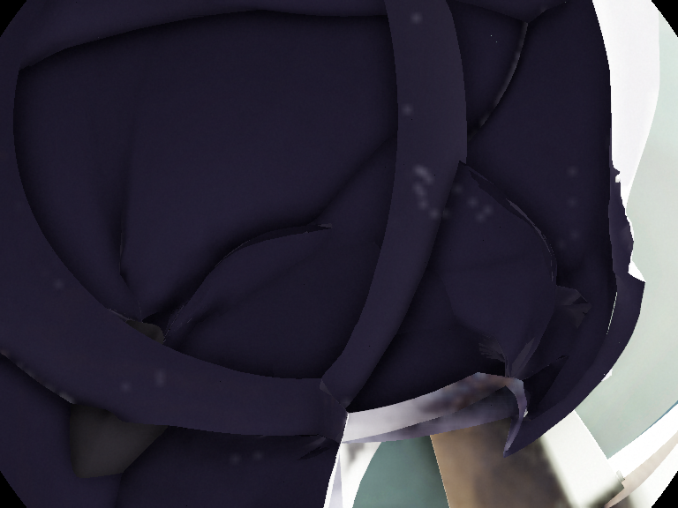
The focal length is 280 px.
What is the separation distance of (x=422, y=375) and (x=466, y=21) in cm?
5.9

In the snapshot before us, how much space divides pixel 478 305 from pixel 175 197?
38 mm

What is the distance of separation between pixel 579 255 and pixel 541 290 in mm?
16

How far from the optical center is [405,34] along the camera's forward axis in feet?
0.046

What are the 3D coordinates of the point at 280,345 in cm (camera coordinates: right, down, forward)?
(-0.7, 1.0, 2.9)

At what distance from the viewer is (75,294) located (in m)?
0.011

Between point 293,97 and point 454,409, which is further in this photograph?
point 293,97

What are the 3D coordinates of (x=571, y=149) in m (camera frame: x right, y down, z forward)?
(0.034, -0.015, 0.028)

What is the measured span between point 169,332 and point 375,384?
26 mm

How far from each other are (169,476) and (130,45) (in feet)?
0.161

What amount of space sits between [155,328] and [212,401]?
0.68 inches

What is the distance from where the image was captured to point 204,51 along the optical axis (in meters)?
0.028

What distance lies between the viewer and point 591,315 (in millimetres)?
16

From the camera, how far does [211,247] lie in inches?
1.60

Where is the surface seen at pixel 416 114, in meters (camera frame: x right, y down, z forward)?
(0.006, -0.010, 0.018)

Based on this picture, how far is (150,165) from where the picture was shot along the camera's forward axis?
2.8cm

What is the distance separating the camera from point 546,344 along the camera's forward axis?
17 mm

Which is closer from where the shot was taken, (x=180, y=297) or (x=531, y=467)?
(x=531, y=467)

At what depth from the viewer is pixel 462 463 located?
0.092ft

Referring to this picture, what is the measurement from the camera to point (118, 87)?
0.072 feet
